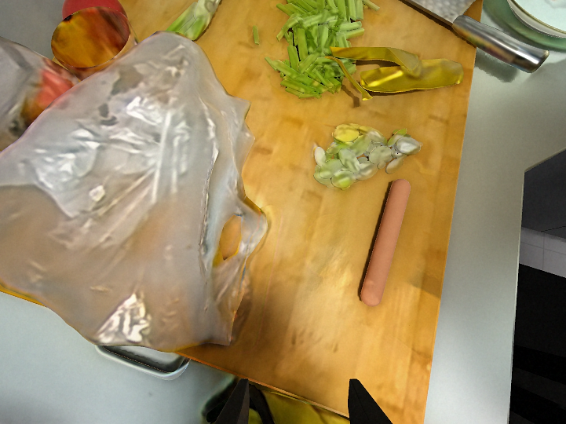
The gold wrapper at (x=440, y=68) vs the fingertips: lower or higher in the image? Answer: higher
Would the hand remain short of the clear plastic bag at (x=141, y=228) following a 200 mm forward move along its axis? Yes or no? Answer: no
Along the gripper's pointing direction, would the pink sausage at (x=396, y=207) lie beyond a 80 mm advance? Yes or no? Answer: yes
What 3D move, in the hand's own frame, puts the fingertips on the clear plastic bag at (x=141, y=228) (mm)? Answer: 113 mm to the left / 20 mm up / 115 mm forward
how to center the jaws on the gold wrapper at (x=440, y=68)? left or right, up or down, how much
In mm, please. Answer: 175 mm to the right / 154 mm up
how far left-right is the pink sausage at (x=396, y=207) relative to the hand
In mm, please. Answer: 102 mm to the right
